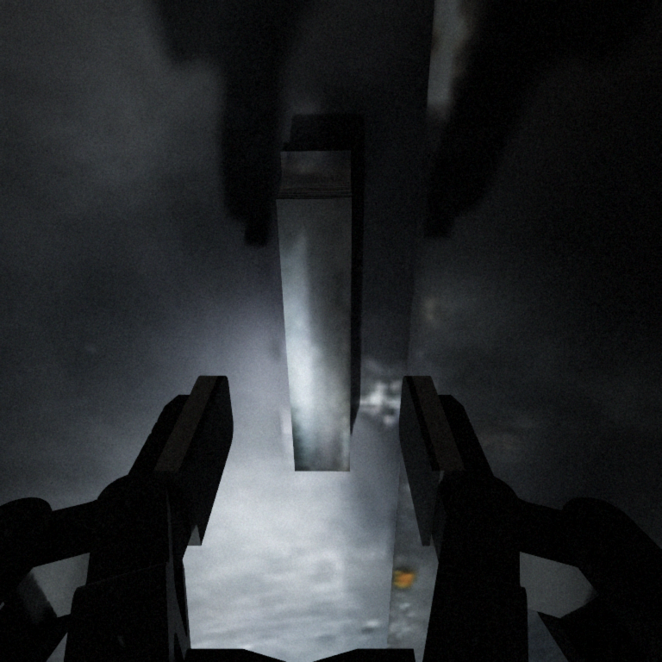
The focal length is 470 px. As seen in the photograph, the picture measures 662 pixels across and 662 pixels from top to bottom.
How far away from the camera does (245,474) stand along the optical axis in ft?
0.644

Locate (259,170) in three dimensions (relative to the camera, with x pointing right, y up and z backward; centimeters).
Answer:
(-2.1, 4.7, -13.8)

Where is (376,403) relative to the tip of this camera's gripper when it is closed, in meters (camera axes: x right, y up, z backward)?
(0.021, -0.006, -0.051)

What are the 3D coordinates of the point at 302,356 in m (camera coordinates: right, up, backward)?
(-0.009, -0.008, -0.147)

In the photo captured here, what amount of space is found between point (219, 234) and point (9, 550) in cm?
9.9

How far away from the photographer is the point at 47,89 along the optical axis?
0.129 meters

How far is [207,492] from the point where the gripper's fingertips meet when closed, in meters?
0.034

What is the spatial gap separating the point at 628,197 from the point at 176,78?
13.6cm

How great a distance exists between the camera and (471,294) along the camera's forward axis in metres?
0.159

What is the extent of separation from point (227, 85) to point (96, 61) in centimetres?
3.5

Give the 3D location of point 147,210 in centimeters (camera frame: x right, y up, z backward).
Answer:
(-5.6, 3.7, -14.4)

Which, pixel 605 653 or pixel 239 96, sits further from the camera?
pixel 239 96

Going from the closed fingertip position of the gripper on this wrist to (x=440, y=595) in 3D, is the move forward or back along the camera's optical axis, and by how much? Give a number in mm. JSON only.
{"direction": "back", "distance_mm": 63}

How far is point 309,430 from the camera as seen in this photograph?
16.1 centimetres

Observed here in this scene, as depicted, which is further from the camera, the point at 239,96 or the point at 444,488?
the point at 239,96

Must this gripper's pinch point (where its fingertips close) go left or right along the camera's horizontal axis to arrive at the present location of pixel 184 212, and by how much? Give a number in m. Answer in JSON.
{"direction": "left", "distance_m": 0.041}

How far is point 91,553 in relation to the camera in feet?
0.246

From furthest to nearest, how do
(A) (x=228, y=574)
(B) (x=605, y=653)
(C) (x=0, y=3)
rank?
(A) (x=228, y=574)
(C) (x=0, y=3)
(B) (x=605, y=653)

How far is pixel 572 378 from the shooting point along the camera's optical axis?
174 mm

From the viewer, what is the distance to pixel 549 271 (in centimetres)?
15.4

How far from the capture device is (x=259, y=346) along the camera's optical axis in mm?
167

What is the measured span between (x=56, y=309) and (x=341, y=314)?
0.100 meters

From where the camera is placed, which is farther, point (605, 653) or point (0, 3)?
point (0, 3)

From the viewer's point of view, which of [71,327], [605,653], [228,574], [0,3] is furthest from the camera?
[228,574]

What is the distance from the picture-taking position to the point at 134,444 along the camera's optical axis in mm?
190

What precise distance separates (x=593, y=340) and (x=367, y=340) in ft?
0.262

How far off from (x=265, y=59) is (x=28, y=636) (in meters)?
0.137
